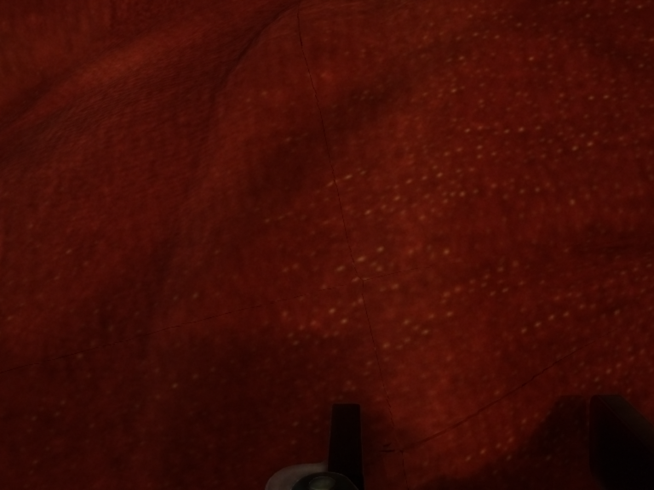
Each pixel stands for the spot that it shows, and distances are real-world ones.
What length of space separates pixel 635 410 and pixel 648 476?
0.068 ft

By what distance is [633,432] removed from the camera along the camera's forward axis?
0.434 ft

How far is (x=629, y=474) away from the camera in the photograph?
0.133 m

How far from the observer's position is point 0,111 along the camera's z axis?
11.46 inches

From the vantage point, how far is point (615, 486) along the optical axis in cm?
14.1

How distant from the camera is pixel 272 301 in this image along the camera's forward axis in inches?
6.51

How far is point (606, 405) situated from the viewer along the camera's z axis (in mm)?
146

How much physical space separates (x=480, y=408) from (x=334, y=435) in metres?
0.041

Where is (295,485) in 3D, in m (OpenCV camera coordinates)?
(-0.005, 0.042, 0.112)

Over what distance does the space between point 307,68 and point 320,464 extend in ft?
0.348

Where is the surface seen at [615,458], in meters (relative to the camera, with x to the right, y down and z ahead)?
(0.065, 0.048, 0.141)

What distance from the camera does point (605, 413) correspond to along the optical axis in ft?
0.476

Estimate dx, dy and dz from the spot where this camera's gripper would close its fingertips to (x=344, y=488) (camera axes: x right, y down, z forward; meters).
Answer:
(-0.034, -0.004, -0.051)

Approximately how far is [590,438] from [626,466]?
0.021 metres

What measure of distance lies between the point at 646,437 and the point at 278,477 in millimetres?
77

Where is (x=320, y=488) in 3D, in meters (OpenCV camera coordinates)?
(-0.001, 0.042, 0.110)

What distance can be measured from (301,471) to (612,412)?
7.2cm

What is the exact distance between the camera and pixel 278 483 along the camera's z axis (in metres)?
0.126

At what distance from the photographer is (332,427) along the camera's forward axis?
14.3 centimetres
